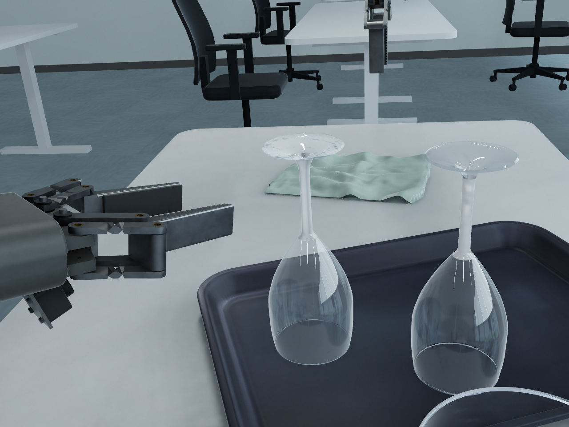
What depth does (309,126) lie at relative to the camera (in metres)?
1.255

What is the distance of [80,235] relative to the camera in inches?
13.07

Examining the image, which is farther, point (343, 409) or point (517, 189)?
point (517, 189)

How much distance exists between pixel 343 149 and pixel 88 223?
804 millimetres

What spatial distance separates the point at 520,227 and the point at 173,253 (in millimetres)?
424

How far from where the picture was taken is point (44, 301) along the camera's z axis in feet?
1.169

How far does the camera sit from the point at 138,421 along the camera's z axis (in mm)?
488

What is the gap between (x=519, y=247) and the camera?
70.7 centimetres

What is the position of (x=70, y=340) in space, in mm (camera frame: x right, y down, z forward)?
(-213, 126, 598)

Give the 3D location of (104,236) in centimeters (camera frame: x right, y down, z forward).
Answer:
(-24.4, 3.2, 81.6)

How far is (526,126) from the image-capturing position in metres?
1.168

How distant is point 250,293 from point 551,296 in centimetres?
31.1

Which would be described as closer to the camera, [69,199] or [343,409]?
[69,199]

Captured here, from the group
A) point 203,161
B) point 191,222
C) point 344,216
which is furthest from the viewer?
point 203,161

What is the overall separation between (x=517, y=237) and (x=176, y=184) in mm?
445

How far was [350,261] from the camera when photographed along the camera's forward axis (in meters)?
0.676

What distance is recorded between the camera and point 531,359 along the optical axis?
20.68 inches
